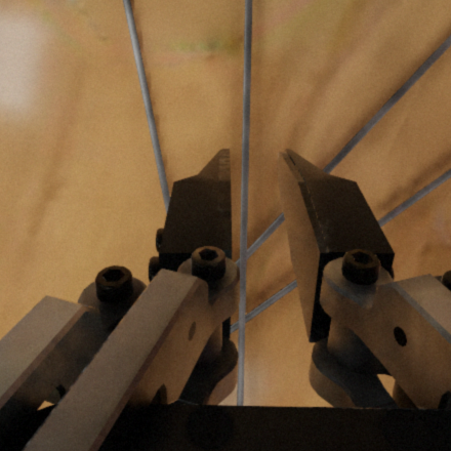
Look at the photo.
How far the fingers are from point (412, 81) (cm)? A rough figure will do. 6
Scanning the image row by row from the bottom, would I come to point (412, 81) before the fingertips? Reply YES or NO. NO
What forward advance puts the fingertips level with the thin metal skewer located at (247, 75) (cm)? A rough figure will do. 3
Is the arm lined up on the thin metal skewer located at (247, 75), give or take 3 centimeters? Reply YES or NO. YES
